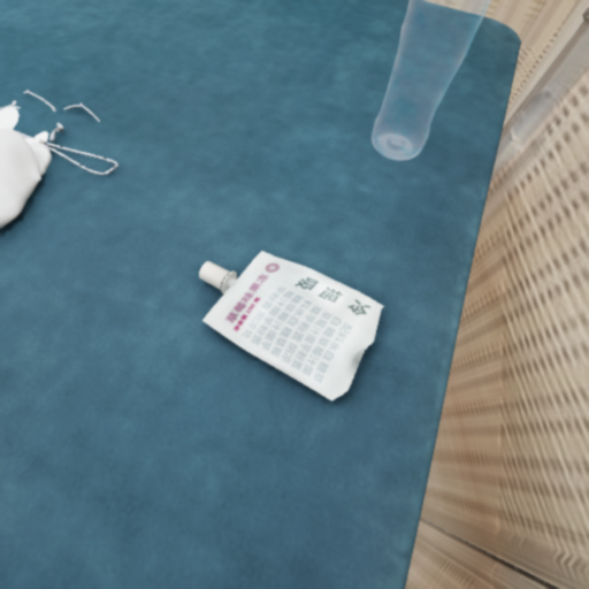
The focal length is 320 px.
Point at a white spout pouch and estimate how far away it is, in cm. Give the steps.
Position in the image: (276, 328)
Opposite edges: (223, 278), (362, 355)
Size in pixels = √((362 - 223)² + (355 - 278)²) = 159 px
Physical size ≈ 11.8 cm
Distance from the camera = focal length × physical size / size in pixels = 320 × 11.8 / 159 = 23.7 cm
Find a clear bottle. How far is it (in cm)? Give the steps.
Position in the image: (431, 67)
Opposite edges: (395, 59), (449, 84)
Size in pixels = √((449 - 395)² + (84 - 59)²) = 60 px
Physical size ≈ 5.0 cm
Distance from the camera = focal length × physical size / size in pixels = 320 × 5.0 / 60 = 26.7 cm
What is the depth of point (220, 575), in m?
0.183
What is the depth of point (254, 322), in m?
0.231
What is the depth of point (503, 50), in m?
0.438
